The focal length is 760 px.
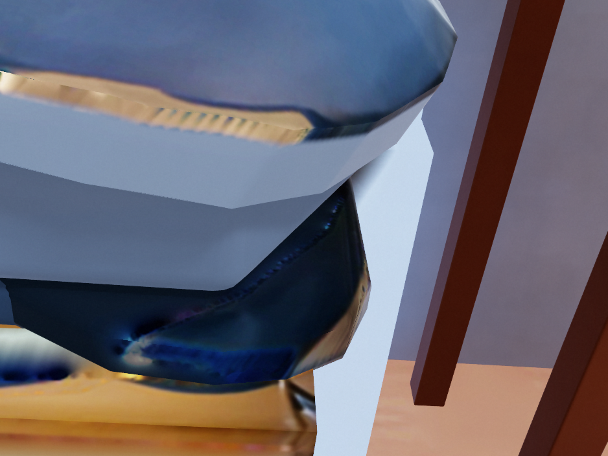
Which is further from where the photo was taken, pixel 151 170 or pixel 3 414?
pixel 3 414

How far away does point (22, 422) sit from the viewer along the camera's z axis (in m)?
0.413

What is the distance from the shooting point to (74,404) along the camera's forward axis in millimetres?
423

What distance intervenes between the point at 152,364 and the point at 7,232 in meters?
0.109

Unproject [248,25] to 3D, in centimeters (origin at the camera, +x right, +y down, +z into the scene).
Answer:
(-2.8, -10.2, 38.2)

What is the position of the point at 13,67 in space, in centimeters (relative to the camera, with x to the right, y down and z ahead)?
(-13.3, -7.3, 34.8)

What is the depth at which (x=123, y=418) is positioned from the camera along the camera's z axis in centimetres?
41.8

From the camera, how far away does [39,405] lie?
420mm

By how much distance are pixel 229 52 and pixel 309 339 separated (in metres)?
0.173

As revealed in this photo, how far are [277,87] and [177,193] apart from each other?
0.237 ft

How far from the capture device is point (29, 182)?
15.58 inches

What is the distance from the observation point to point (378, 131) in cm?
42.7

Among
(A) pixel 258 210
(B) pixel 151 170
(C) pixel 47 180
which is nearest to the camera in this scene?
(B) pixel 151 170

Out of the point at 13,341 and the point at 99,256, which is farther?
the point at 13,341

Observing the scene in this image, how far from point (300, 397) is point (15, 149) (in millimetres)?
208

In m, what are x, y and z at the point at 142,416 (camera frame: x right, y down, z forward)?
(-0.089, 0.104, 0.420)

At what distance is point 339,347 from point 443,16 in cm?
23.1

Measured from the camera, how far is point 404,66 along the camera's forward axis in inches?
17.35

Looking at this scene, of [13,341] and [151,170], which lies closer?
[151,170]

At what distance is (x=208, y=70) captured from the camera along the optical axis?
36.6cm

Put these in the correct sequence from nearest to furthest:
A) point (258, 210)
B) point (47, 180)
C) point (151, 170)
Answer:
point (151, 170), point (47, 180), point (258, 210)

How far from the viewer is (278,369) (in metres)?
0.447

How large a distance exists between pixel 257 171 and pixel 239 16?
7.9 centimetres
